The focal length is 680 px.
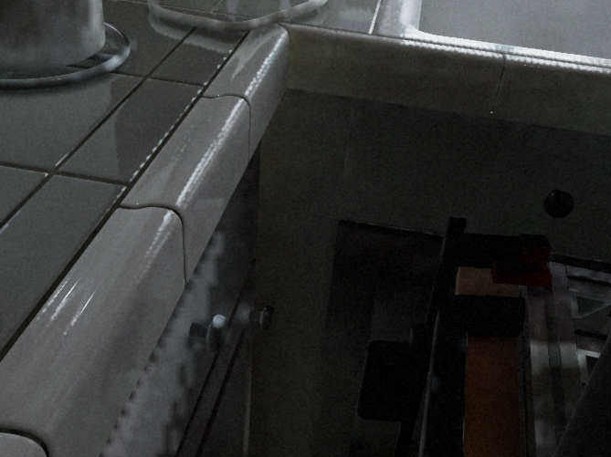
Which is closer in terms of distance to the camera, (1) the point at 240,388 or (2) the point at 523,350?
(2) the point at 523,350

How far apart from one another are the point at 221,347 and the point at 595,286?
33.6 cm

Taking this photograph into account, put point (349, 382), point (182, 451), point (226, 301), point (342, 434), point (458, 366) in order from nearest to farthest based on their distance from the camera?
point (458, 366) → point (182, 451) → point (226, 301) → point (349, 382) → point (342, 434)

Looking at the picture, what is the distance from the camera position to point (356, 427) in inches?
35.66

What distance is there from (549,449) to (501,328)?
0.14m

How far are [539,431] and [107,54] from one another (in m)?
0.41

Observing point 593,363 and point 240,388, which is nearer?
point 593,363

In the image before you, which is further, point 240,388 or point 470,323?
point 240,388

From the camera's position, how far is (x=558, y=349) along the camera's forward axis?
522mm

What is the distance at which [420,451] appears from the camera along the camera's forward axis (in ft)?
1.47

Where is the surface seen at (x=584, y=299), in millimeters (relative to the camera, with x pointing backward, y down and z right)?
(-584, 62, 244)

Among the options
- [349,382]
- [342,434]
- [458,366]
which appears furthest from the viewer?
[342,434]

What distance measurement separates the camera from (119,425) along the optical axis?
14.82 inches

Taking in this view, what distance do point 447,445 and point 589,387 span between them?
25.9cm

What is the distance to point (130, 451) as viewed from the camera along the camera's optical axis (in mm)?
404

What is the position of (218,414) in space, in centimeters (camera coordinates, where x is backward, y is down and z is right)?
(-64.8, 17.9, -8.3)

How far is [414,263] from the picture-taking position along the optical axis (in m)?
0.74

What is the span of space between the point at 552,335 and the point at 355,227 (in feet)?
0.86

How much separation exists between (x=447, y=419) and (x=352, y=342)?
0.37 meters

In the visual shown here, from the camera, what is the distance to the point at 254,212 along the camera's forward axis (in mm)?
686

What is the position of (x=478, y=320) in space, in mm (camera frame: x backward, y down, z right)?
(-559, 77, 144)

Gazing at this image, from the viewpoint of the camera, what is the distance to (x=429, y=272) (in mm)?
747

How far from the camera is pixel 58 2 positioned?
461 mm
